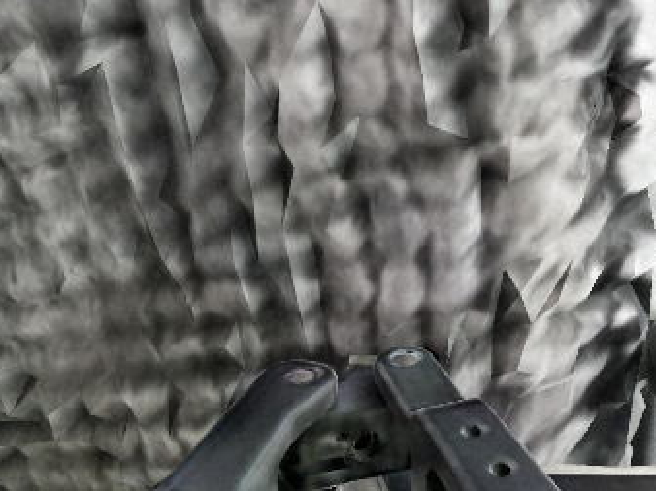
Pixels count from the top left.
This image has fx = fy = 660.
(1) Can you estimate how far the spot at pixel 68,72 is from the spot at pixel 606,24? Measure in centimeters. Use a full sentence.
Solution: The estimated distance from the spot at pixel 68,72 to the spot at pixel 606,24 is 10.0 centimeters.
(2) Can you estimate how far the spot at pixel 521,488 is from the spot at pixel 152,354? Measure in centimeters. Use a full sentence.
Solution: The estimated distance from the spot at pixel 521,488 to the spot at pixel 152,354 is 9.3 centimeters.
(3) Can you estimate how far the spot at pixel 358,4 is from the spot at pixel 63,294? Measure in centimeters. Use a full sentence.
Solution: The estimated distance from the spot at pixel 358,4 to the spot at pixel 63,294 is 8.9 centimeters.
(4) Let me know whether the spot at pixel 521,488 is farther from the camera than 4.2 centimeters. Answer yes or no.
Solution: Yes
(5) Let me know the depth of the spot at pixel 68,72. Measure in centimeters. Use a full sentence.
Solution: The picture puts the spot at pixel 68,72 at a depth of 13.0 centimeters.
